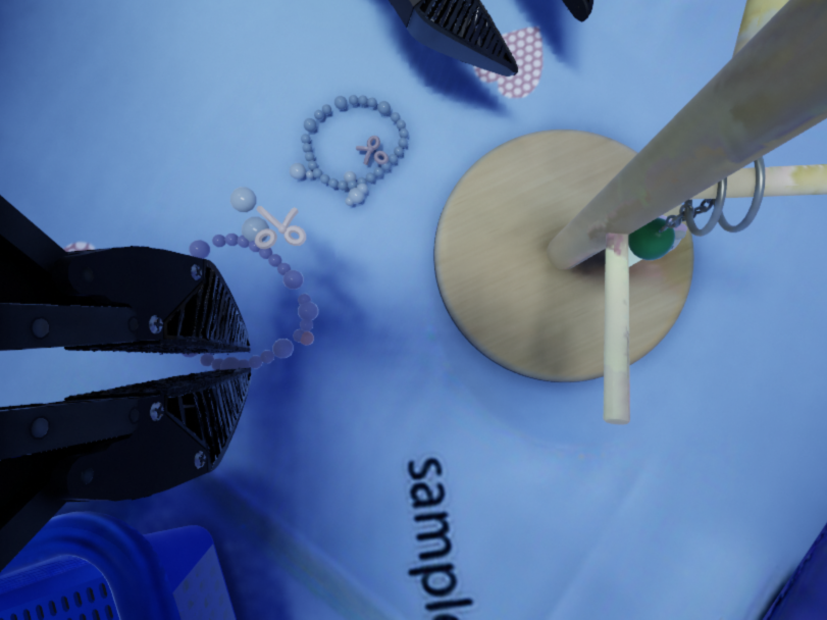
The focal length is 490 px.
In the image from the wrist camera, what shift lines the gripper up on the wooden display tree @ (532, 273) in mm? right: 125 and up: 44
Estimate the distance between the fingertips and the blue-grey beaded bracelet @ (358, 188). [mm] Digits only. 128
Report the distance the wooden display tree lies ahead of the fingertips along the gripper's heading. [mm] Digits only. 82
